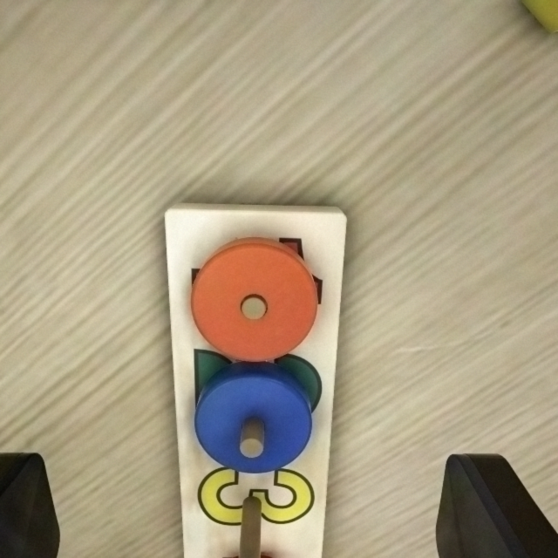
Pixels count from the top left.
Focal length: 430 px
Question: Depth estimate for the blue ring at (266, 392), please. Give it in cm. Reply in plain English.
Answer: Around 13.3 cm.

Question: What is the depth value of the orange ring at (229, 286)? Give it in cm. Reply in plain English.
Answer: 12.2 cm, roughly.

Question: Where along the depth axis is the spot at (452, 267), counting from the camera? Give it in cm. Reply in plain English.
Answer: The depth is 14.5 cm.

